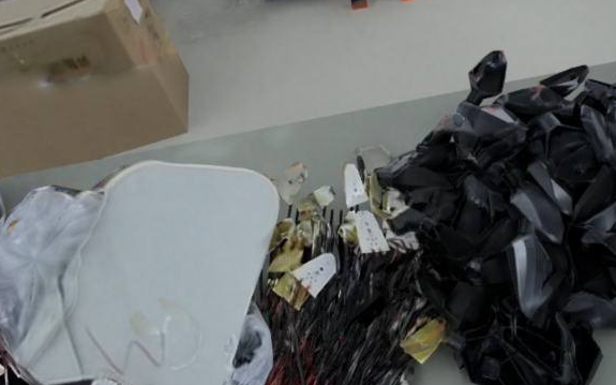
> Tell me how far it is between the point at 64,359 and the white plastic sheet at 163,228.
The 3D distance between the point at 64,359 and the white plastic sheet at 163,228 comes to 15.0 cm.
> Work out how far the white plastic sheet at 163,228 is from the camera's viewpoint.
The white plastic sheet at 163,228 sits 65.3 cm from the camera.
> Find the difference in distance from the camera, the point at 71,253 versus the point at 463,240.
The depth gap between the point at 463,240 and the farther point at 71,253 is 10.7 cm.
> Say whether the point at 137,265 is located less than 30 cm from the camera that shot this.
no
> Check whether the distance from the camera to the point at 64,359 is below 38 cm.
no
